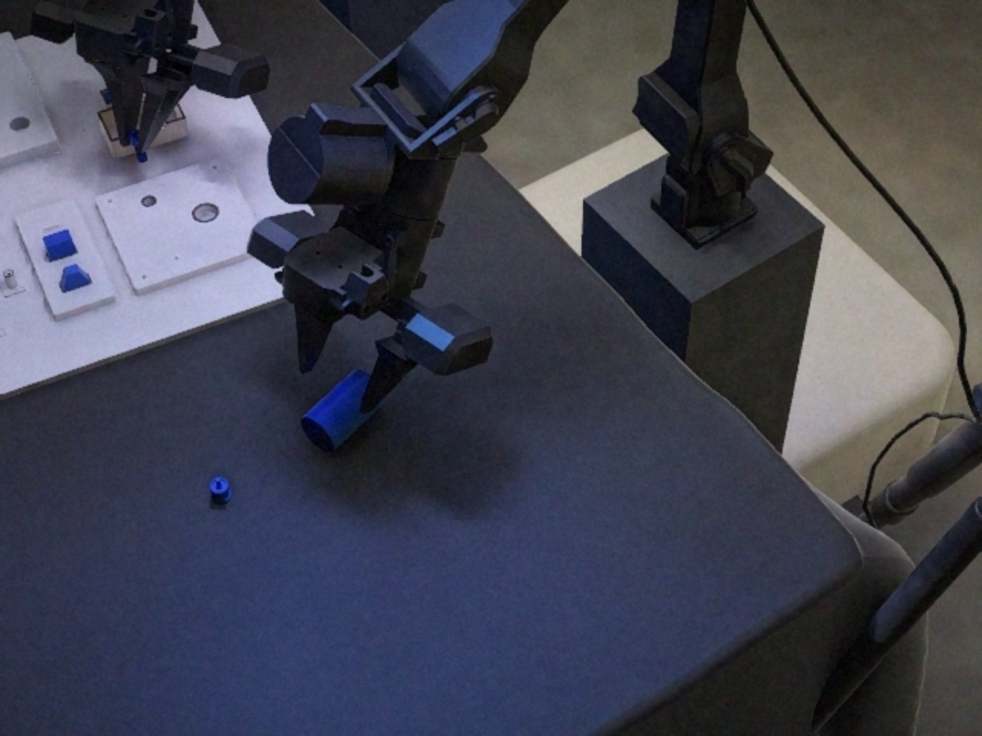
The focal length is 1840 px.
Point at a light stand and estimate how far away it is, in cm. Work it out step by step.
Pixel: (899, 615)
Edges: (883, 604), (911, 628)
Size in the image = √((911 - 883)² + (628 - 604)²) = 37 px
Real size ≈ 2.5 cm
Depth = focal length · real size / size in the image = 1840 · 2.5 / 37 = 124.3 cm
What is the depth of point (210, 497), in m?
1.33
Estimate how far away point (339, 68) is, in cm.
161.5
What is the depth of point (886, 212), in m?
2.51
